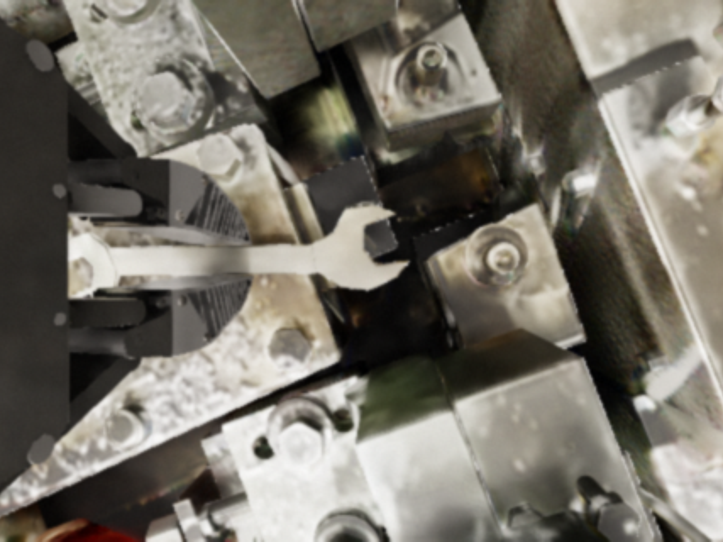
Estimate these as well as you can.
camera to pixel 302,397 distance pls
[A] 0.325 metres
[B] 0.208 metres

B

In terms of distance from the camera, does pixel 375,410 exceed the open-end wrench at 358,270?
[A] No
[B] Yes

A

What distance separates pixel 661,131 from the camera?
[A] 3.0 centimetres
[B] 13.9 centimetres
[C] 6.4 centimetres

B

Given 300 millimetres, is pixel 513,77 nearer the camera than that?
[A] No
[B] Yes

B

